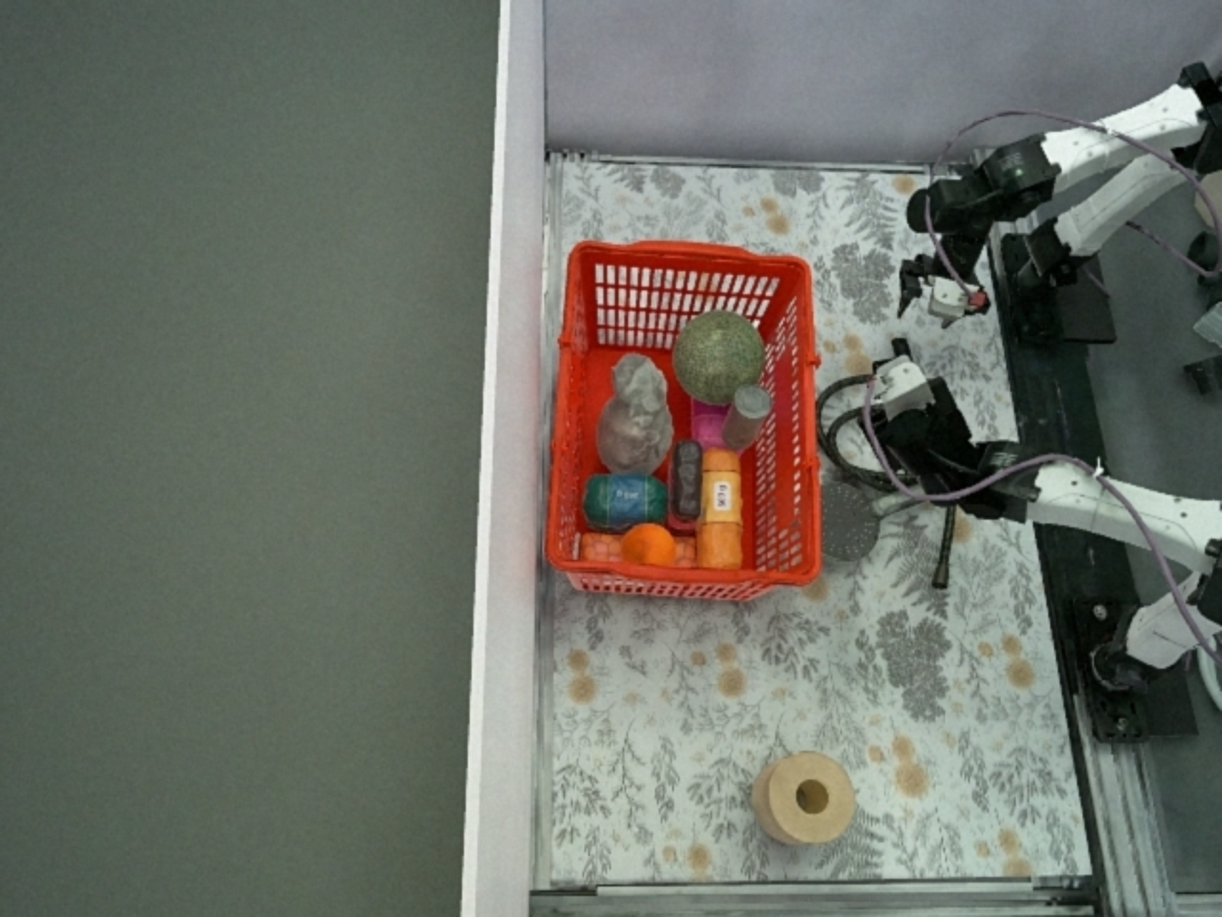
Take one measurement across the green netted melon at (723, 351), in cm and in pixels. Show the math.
Physical size ≈ 12.6 cm
Edge pixels: (679, 383), (756, 328)
Size in pixels = sqrt((756 - 679)^2 + (383 - 328)^2) = 95 px
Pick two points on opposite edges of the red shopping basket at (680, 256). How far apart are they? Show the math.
Physical size ≈ 46.5 cm
Edge pixels: (680, 595), (702, 242)
Size in pixels = sqrt((702 - 680)^2 + (595 - 242)^2) = 354 px
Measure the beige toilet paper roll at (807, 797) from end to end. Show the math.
Physical size ≈ 13.1 cm
Edge pixels: (752, 797), (854, 797)
Size in pixels = 854 - 752 = 102 px
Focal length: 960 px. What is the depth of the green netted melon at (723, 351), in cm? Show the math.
Depth = focal length * physical size / size in pixels = 960 * 12.6 / 95 = 127.3 cm
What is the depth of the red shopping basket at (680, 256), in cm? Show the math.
Depth = focal length * physical size / size in pixels = 960 * 46.5 / 354 = 126.1 cm
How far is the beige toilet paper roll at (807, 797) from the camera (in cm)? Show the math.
Depth = focal length * physical size / size in pixels = 960 * 13.1 / 102 = 123.3 cm
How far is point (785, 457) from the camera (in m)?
1.262
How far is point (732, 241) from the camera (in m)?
1.573
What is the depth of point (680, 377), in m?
1.319
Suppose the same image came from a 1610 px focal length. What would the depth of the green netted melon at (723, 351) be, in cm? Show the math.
Depth = focal length * physical size / size in pixels = 1610 * 12.6 / 95 = 213.5 cm
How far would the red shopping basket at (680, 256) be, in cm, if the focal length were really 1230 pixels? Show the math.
Depth = focal length * physical size / size in pixels = 1230 * 46.5 / 354 = 161.6 cm
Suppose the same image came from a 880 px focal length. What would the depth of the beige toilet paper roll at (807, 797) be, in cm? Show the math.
Depth = focal length * physical size / size in pixels = 880 * 13.1 / 102 = 113.0 cm
